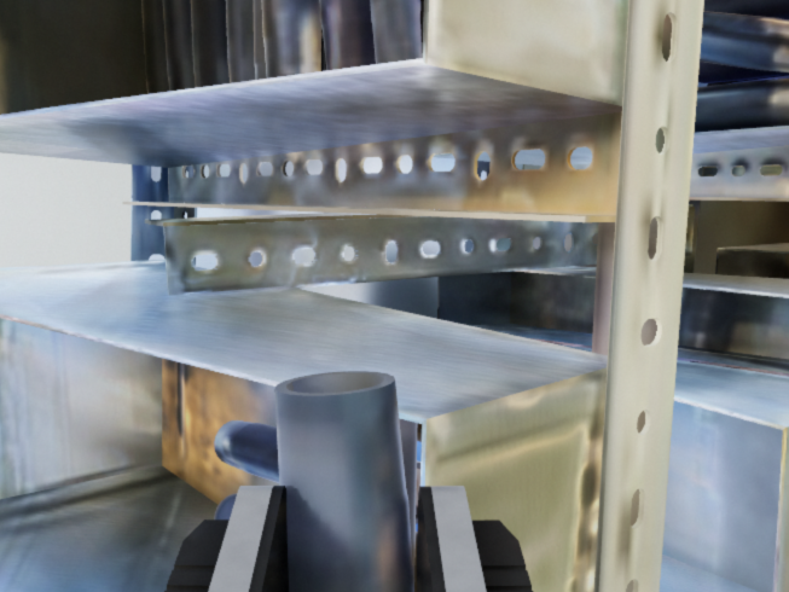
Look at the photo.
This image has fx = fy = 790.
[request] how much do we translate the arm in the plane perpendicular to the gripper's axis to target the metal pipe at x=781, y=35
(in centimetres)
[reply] right by 19.1 centimeters / up by 6.3 centimeters
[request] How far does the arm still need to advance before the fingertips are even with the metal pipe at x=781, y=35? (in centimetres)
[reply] 29.5 centimeters
